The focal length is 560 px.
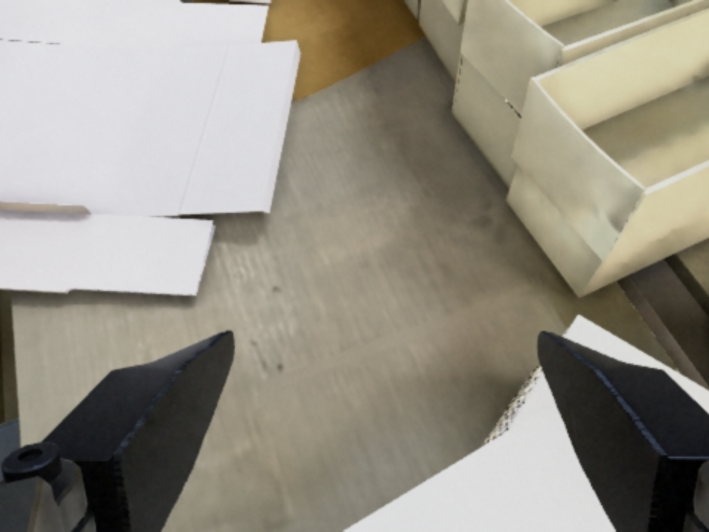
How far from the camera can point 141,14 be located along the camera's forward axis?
1.467 feet

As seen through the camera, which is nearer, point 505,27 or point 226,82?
point 505,27

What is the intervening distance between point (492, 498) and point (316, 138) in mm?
265

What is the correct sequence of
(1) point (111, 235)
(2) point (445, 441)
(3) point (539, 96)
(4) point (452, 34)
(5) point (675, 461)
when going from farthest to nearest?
(4) point (452, 34) > (1) point (111, 235) > (2) point (445, 441) > (3) point (539, 96) > (5) point (675, 461)

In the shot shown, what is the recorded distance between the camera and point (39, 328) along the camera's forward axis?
1.035 ft

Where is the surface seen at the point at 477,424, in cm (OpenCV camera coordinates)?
(6.2, 7.9, 27.8)

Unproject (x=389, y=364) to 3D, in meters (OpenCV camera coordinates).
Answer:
(0.019, 0.052, 0.296)

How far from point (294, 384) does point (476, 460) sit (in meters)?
0.12

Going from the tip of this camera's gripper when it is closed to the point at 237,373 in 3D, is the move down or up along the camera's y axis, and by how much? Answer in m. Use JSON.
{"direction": "down", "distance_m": 0.038}

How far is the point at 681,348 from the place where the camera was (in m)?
0.30

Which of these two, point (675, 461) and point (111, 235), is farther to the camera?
point (111, 235)

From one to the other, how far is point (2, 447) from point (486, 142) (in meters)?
0.88

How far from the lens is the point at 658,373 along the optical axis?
3.83 inches

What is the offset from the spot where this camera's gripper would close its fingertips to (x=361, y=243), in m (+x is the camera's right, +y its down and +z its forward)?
(-0.004, -0.031, 0.197)

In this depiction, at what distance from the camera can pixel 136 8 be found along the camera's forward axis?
45.0 cm

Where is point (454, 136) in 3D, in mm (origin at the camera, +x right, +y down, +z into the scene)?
(68, -88, 378)

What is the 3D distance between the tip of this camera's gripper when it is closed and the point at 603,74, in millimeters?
213

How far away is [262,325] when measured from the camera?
0.31m

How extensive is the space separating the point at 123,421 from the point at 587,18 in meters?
0.37

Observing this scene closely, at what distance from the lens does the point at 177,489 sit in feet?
0.33

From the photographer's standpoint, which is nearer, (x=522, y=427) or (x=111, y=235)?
(x=522, y=427)

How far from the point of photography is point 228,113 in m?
0.38

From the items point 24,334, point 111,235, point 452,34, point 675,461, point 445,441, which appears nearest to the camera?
point 675,461

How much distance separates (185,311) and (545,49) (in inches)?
9.15

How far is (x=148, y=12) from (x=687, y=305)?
43.6 centimetres

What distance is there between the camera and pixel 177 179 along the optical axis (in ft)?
1.17

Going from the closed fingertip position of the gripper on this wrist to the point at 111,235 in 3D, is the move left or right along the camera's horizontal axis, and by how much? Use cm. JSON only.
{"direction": "left", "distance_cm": 15.0}
